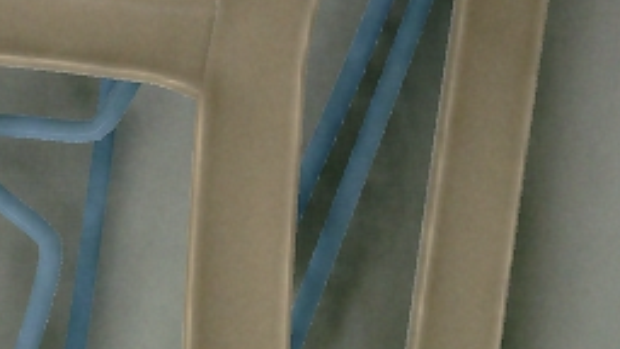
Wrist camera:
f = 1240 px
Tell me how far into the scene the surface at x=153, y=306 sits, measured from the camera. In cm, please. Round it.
22

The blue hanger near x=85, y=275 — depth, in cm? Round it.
22

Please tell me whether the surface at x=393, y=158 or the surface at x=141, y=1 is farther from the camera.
surface at x=393, y=158

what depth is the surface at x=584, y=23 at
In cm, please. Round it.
22

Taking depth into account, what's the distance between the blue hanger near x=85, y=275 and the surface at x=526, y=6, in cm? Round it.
9

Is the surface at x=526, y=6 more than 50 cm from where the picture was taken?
no

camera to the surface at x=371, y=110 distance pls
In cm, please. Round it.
21

